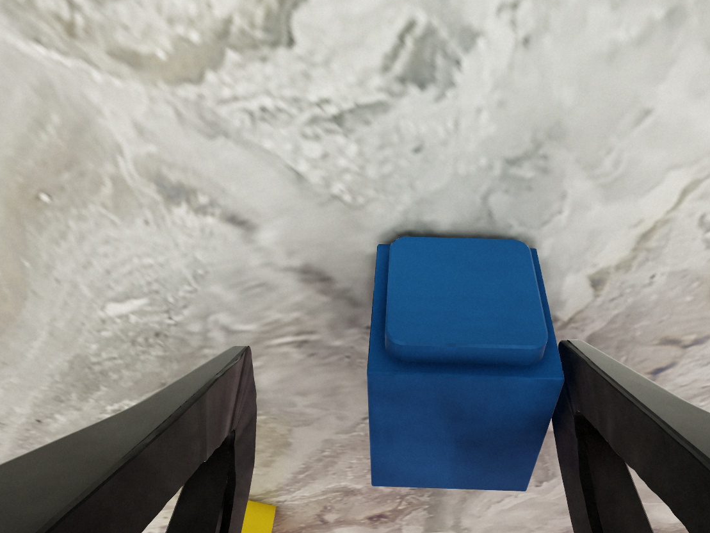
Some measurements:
Query: how far do the fingers have to go forward to get to the spot at pixel x=667, y=384
Result: The spot at pixel x=667, y=384: 3.1 cm.
Query: how far do the fingers have to go forward to get to the spot at pixel x=203, y=168
Result: The spot at pixel x=203, y=168: 1.6 cm.
Query: Tell me the sideways distance I'd have to cover to line up with the spot at pixel x=203, y=168.
Result: 3.7 cm left, more or less.
Query: Tell me whether the hand should shift up or down, as the wrist camera sees it, to point at the spot at pixel x=667, y=384.
Result: It has to go down to point at the spot at pixel x=667, y=384.
